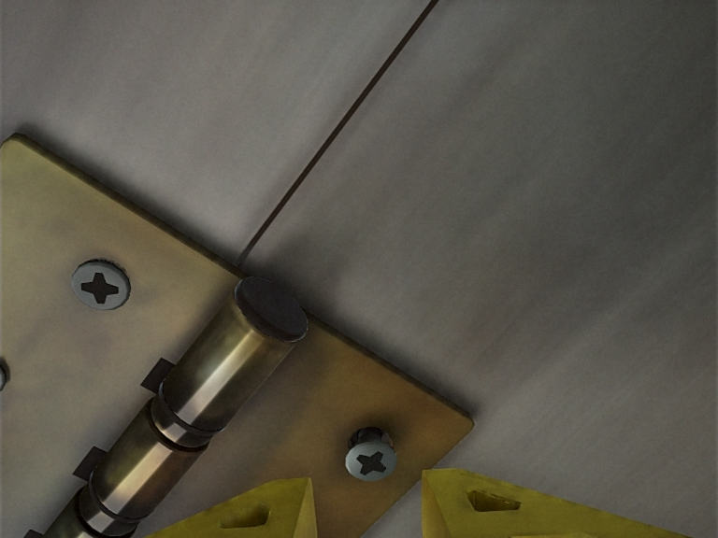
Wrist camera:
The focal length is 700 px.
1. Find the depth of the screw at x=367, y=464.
0.104m
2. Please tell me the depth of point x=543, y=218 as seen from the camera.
0.094m
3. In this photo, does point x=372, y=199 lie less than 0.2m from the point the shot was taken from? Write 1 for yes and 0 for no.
1
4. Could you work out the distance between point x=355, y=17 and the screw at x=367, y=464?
0.063m
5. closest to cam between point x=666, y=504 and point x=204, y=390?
point x=204, y=390
